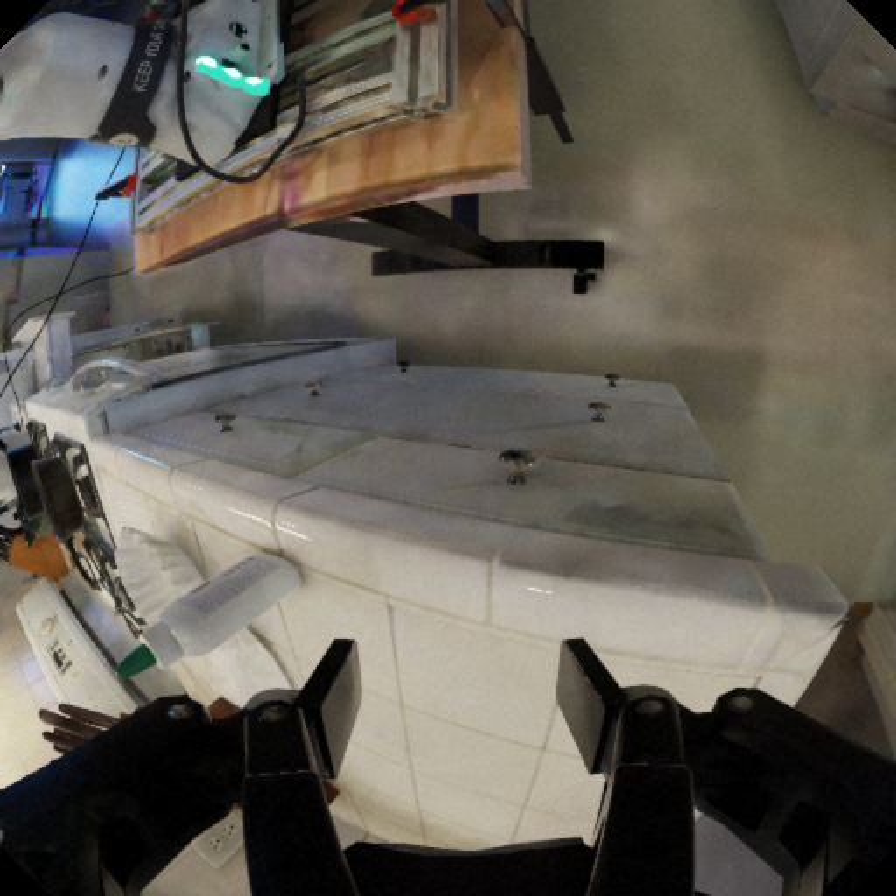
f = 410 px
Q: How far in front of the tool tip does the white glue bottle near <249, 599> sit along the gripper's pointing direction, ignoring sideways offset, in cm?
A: Roughly 11.9 centimetres ahead of the tips.
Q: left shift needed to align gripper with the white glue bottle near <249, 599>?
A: Yep.
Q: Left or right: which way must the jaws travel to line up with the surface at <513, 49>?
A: My answer: right.
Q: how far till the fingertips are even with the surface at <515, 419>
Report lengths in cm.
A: 39.8 centimetres.
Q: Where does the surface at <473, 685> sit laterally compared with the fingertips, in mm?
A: Probably 12 millimetres right.
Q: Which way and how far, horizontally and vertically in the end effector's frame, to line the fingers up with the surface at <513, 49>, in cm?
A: To line the gripper up with the surface at <513, 49> in its own frame, it should move 4.6 centimetres right and 36.3 centimetres up.
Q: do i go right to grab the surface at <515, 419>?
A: Yep.
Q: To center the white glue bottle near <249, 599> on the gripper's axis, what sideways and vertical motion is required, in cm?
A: It's 12.9 centimetres left and 3.2 centimetres down in the gripper's frame.
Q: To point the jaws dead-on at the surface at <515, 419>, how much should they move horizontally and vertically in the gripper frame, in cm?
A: The sideways and vertical offset from the gripper's axis to the surface at <515, 419> is 8.0 centimetres right and 10.2 centimetres up.
